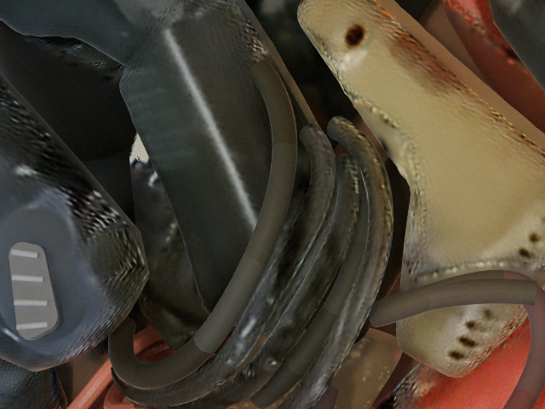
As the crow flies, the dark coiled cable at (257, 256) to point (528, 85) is 6.6 in.
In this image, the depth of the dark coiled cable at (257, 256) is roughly 22.7 in.
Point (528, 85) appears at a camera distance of 27.5 in.
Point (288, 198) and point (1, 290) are 3.8 in apart.
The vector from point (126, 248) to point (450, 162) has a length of 4.4 in.
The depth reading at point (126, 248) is 24.0 in.
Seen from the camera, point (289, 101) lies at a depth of 23.6 in.
